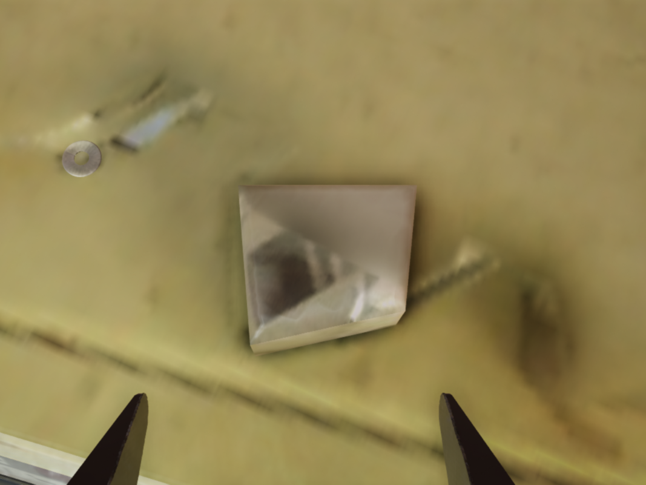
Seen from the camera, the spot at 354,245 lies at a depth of 0.172 m.
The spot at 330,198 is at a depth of 0.175 m.
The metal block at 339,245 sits 0.172 m from the camera.
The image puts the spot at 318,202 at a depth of 0.174 m.
